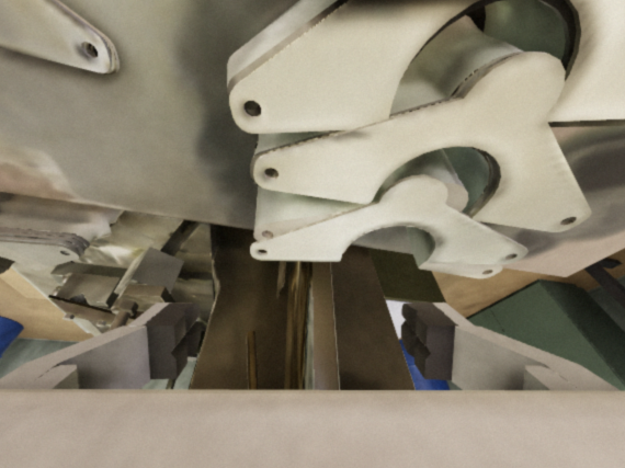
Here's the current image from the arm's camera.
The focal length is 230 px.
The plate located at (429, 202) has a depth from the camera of 5.1 inches.
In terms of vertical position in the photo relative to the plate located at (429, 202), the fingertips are further down.
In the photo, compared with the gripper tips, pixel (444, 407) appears lower.
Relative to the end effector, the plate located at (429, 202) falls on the right.
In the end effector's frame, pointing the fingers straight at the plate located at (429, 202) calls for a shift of 2.9 inches right and 1.7 inches up.
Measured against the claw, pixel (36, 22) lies left.
